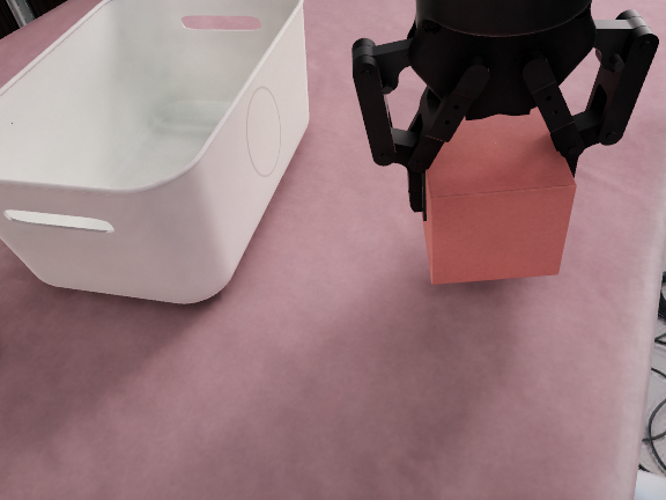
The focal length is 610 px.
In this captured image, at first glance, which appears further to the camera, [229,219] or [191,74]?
[191,74]

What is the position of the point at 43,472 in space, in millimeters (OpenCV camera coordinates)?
(-154, 118, 329)

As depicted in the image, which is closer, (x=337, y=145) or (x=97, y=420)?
(x=97, y=420)

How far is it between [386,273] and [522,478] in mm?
152

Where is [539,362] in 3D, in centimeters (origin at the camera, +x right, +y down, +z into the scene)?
(11.5, 6.3, 33.6)

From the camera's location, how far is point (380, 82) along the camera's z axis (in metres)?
0.28

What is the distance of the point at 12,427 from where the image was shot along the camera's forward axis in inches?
13.84

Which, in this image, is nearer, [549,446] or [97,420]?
[549,446]

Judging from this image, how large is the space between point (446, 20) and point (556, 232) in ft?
0.43

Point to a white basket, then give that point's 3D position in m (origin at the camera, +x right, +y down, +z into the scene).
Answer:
[172,154], at (-0.135, -0.080, 0.518)

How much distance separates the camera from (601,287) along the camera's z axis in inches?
14.41

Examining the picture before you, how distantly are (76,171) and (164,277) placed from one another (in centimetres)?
15.5

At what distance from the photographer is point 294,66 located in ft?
1.47

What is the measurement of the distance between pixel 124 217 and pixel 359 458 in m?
0.17

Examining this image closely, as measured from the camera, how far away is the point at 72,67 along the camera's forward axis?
458 mm

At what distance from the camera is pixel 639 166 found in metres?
0.44

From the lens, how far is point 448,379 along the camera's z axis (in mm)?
336

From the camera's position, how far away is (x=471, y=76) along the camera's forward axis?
27.0 cm
